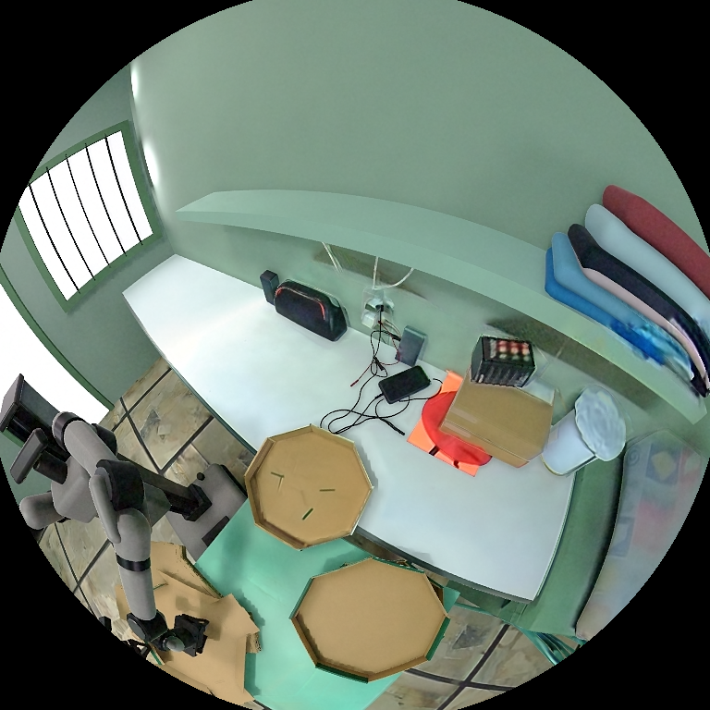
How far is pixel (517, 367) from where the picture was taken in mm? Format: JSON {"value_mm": 505}
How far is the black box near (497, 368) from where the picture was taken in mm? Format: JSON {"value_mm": 523}
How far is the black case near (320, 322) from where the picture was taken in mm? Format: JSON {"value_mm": 860}
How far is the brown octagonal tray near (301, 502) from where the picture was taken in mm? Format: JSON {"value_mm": 559}
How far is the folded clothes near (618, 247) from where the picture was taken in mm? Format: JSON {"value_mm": 181}
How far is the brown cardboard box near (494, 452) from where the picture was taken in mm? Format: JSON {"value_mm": 586}
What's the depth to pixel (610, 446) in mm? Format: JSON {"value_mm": 356}
